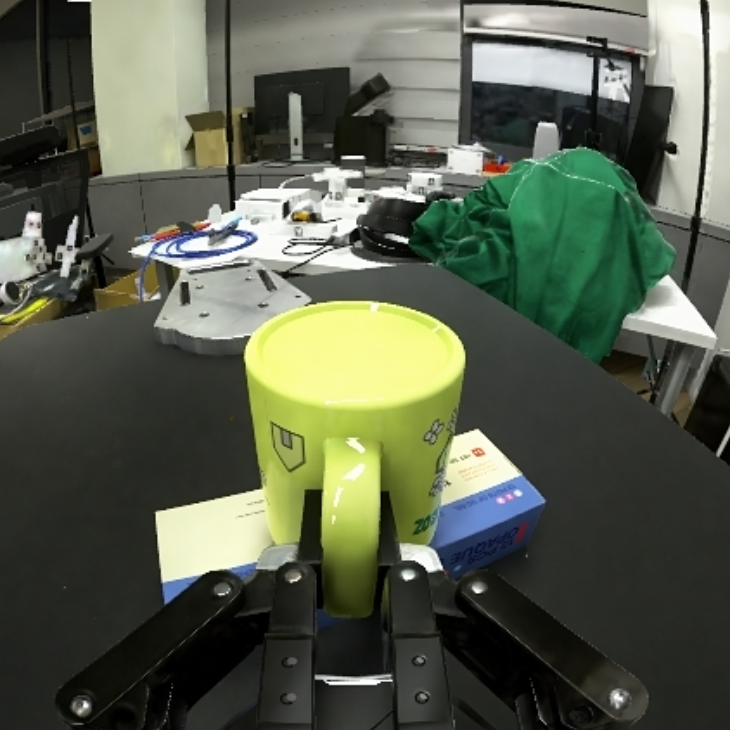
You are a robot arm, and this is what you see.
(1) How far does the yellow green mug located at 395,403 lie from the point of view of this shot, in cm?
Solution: 13.6
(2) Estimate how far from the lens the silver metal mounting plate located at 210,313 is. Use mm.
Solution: 490
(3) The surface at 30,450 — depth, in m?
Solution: 0.302
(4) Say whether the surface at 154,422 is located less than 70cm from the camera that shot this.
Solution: yep
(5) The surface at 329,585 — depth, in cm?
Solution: 12.4
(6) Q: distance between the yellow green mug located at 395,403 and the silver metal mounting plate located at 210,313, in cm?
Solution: 40.6
